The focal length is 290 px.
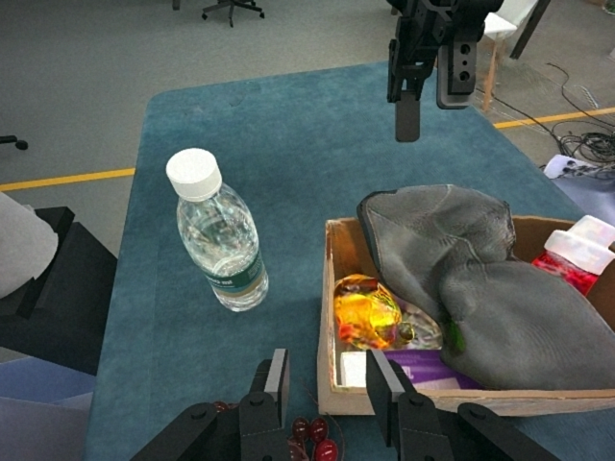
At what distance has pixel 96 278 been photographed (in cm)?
47.7

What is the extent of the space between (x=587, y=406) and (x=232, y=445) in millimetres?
270

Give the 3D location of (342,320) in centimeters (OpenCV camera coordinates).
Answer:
(3.0, 7.6, 24.6)

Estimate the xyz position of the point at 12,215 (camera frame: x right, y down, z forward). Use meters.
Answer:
(-0.365, -0.018, 0.358)

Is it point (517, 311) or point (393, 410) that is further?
point (517, 311)

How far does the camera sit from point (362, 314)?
0.239 m

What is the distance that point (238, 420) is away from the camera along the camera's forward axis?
100 millimetres

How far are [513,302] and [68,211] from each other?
57.3cm

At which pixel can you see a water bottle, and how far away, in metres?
[214, 240], 0.224 metres

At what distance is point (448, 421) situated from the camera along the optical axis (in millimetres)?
99

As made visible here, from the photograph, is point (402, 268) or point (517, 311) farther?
point (402, 268)

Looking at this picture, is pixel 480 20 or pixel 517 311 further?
pixel 517 311

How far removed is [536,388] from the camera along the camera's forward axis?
0.641 feet

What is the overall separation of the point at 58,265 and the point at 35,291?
0.044 meters

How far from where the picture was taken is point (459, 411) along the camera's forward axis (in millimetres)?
97

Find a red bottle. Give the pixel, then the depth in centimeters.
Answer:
(585, 279), 21.8 centimeters

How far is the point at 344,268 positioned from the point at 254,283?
0.098 m

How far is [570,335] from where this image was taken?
0.200 meters

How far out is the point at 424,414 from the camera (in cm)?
9.5

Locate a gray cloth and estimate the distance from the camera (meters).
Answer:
(447,267), 0.248 meters
